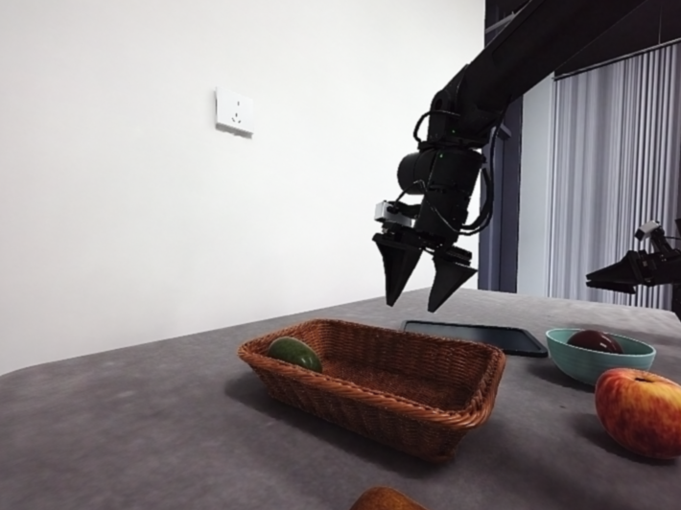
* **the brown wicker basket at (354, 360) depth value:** 0.463 m
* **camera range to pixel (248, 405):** 0.362 m
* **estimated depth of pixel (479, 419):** 0.223 m
